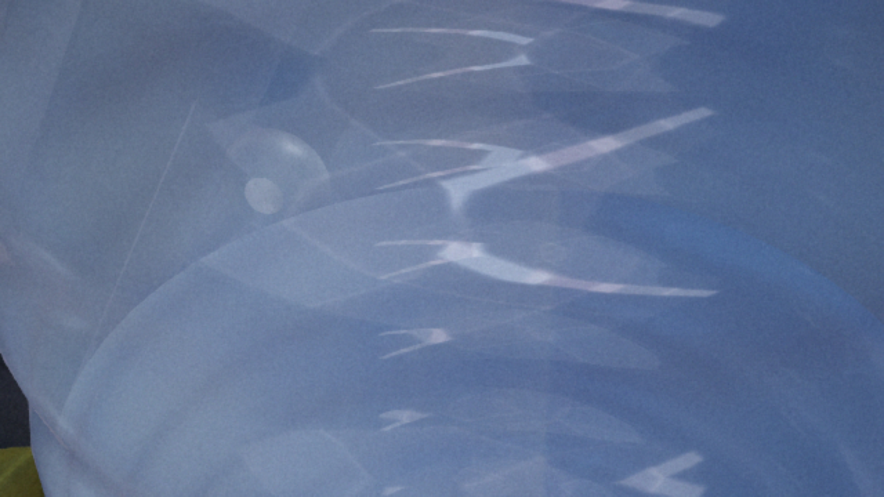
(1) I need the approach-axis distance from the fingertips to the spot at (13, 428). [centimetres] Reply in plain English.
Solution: Approximately 4.4 cm.
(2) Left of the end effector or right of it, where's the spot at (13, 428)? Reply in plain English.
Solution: The spot at (13, 428)? left.
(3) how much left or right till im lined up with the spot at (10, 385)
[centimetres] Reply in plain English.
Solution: 6.8 cm to the left.
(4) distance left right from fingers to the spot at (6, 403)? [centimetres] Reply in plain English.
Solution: Approximately 6.9 cm to the left.
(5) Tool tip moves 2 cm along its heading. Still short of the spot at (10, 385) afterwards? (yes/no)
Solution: Yes
